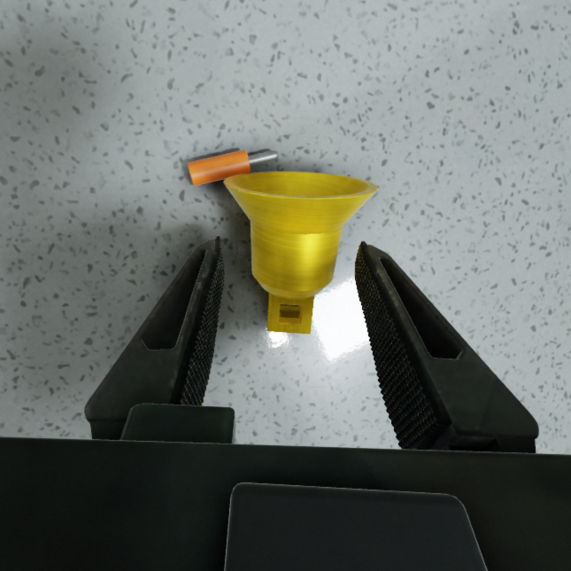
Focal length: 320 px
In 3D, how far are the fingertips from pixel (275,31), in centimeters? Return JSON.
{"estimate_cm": 9.3}
